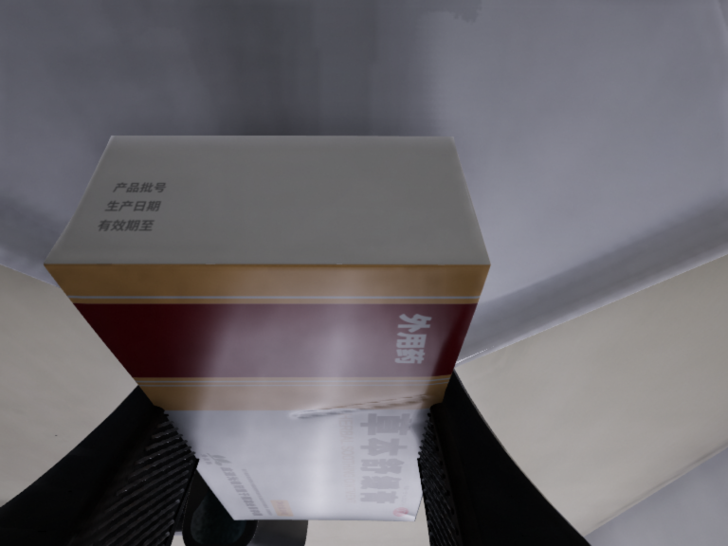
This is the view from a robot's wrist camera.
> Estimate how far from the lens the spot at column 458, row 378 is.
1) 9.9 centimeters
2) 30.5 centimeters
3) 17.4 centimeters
1
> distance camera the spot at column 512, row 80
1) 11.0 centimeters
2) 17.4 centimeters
1
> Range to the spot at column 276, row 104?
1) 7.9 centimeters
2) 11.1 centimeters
2
